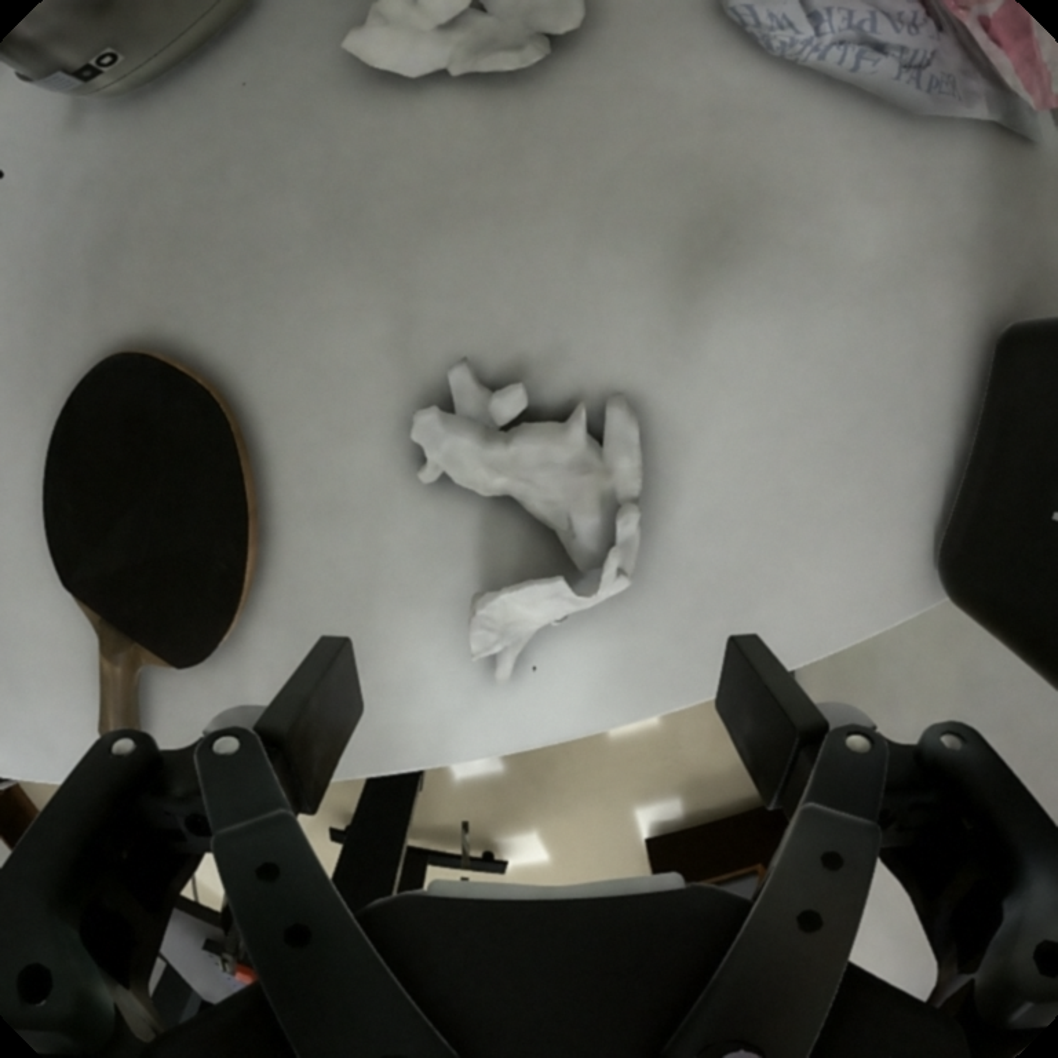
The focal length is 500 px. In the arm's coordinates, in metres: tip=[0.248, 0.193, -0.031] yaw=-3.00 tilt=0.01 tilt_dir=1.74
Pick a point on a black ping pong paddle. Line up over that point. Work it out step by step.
Black ping pong paddle: pixel (170, 548)
Going straight down, the gripper lands at: (537, 581)
Error right in the picture ≈ -0.174 m
Error up in the picture ≈ -0.001 m
Picture right, in the arm's axes = (cos(yaw), sin(yaw)) = (cos(-3.00), sin(-3.00)) = (-0.990, -0.141)
Picture up, in the arm's axes = (-sin(yaw), cos(yaw)) = (0.141, -0.990)
Move = error right * picture right + error up * picture up = -0.174 * (-0.990, -0.141) + (-0.001) * (0.141, -0.990) = (0.172, 0.026) m
New position = tip + move = (0.248, 0.193) + (0.172, 0.026) = (0.420, 0.219) m
Distance to move = sqrt(0.172^2 + 0.026^2) = 0.174 m
Lined up before moving (within 0.02 m)? 0.174 >= 0.02, so no
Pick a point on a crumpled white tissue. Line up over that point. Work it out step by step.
Crumpled white tissue: pixel (599, 480)
Going straight down, the gripper lands at: (537, 581)
Error right in the picture ≈ 0.023 m
Error up in the picture ≈ 0.028 m
Picture right, in the arm's axes = (cos(yaw), sin(yaw)) = (cos(-3.00), sin(-3.00)) = (-0.990, -0.141)
Picture up, in the arm's axes = (-sin(yaw), cos(yaw)) = (0.141, -0.990)
Move = error right * picture right + error up * picture up = 0.023 * (-0.990, -0.141) + 0.028 * (0.141, -0.990) = (-0.019, -0.031) m
New position = tip + move = (0.248, 0.193) + (-0.019, -0.031) = (0.229, 0.162) m
Distance to move = sqrt((-0.019)^2 + (-0.031)^2) = 0.036 m
Lined up before moving (within 0.02 m)? 0.036 >= 0.02, so no
